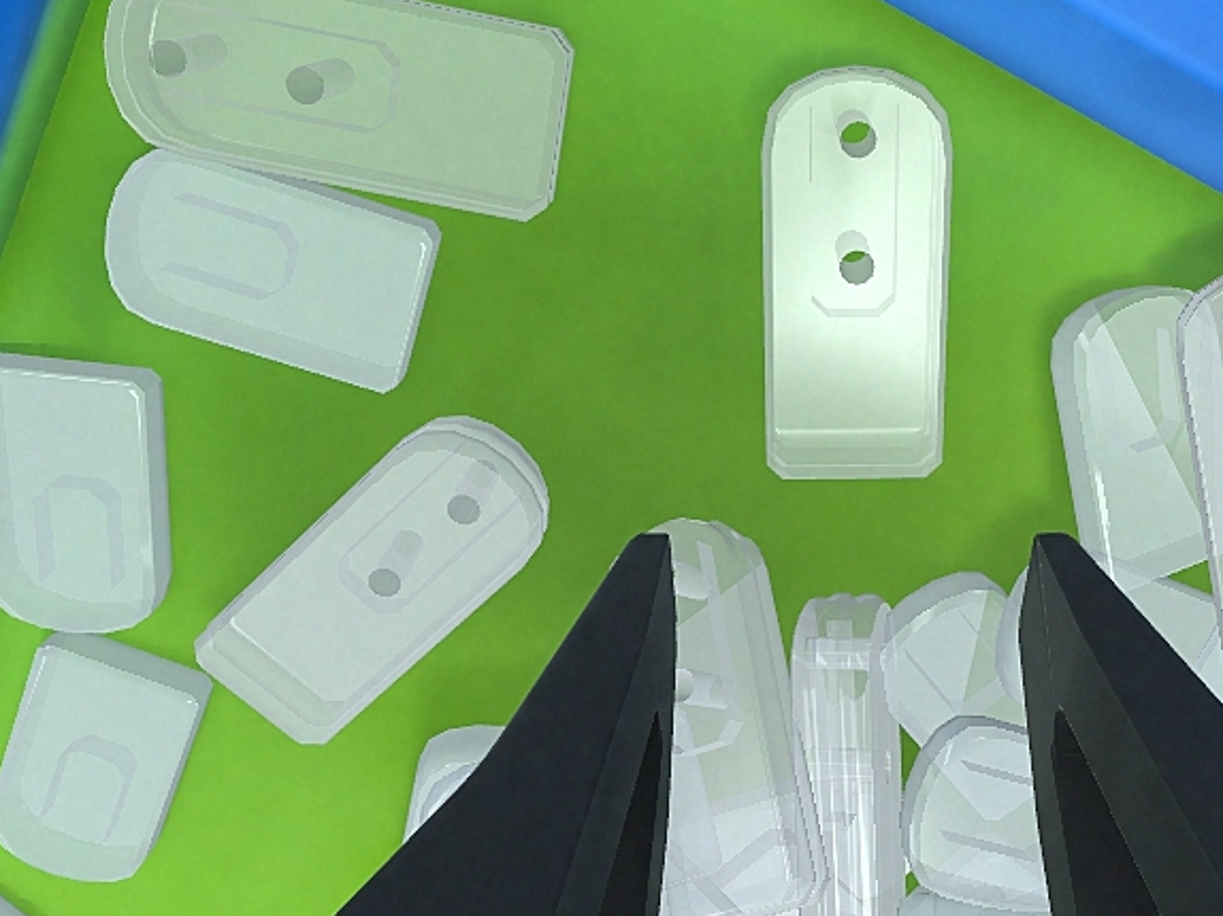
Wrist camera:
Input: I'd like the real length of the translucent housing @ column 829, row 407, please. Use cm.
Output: I'd guess 4.8 cm.
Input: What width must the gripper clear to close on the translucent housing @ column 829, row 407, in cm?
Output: About 2.1 cm across.
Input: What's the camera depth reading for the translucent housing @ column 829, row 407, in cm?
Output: Looks like 14.1 cm.
